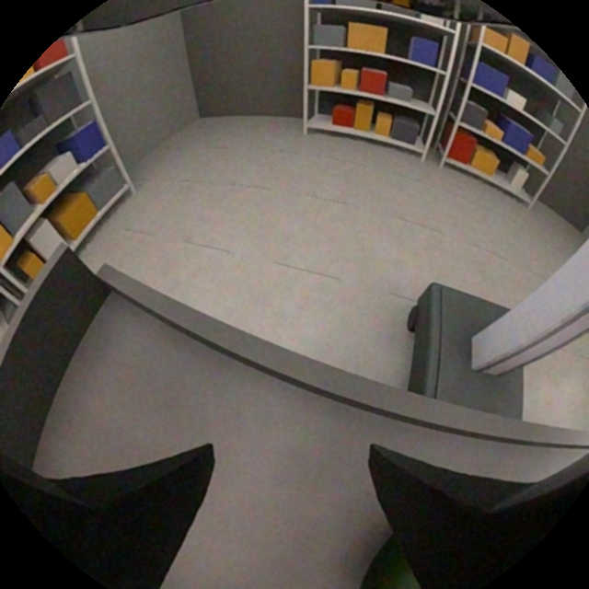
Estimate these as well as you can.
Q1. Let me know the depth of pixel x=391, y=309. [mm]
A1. 1074 mm.

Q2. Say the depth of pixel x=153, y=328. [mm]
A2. 179 mm.

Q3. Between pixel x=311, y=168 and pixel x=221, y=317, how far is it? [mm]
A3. 1327 mm.

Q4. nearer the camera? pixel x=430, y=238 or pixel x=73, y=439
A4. Pixel x=73, y=439.

